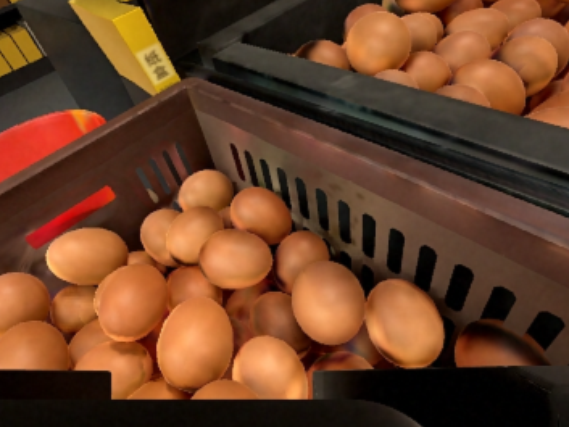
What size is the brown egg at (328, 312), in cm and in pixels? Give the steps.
Real size: about 4.6 cm
Edge pixels: (328, 261), (328, 344)
Apparent size = 344 - 261 = 83 px
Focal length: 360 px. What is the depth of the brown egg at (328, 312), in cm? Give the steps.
Depth = focal length * real size / apparent size = 360 * 4.6 / 83 = 20.0 cm
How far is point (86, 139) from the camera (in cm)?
26.2
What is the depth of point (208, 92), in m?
0.271
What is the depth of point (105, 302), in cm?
20.4
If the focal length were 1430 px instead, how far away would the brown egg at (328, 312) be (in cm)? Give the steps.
Depth = focal length * real size / apparent size = 1430 * 4.6 / 83 = 79.3 cm
